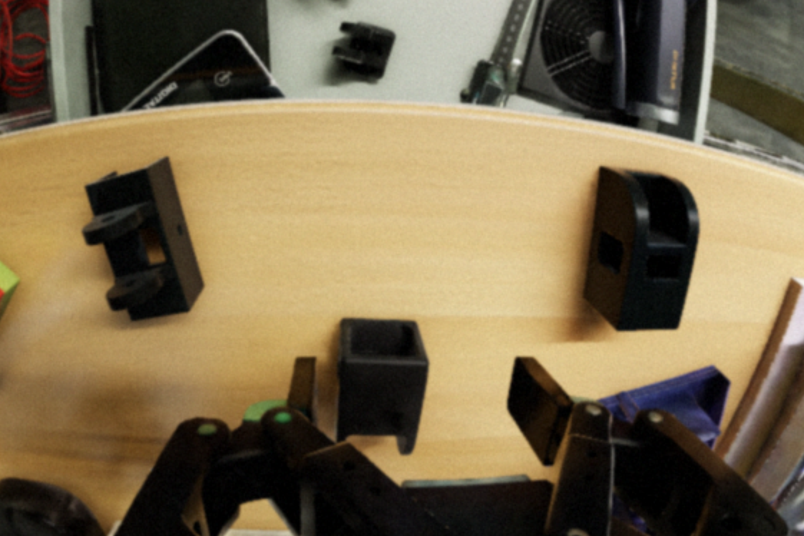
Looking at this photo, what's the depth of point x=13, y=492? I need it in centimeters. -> The depth of point x=13, y=492 is 32.6 cm.
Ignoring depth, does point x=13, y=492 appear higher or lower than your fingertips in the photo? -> Point x=13, y=492 is lower in the photo.
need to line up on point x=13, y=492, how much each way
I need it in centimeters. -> In its own frame, the gripper should go toward point x=13, y=492 by 29.7 cm left and 16.7 cm down.
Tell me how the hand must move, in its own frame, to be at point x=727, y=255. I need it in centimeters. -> I can touch point x=727, y=255 with my fingertips by moving 24.0 cm right, 3.1 cm up and 9.6 cm forward.
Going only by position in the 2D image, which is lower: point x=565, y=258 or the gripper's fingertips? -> The gripper's fingertips are lower in the 2D image.
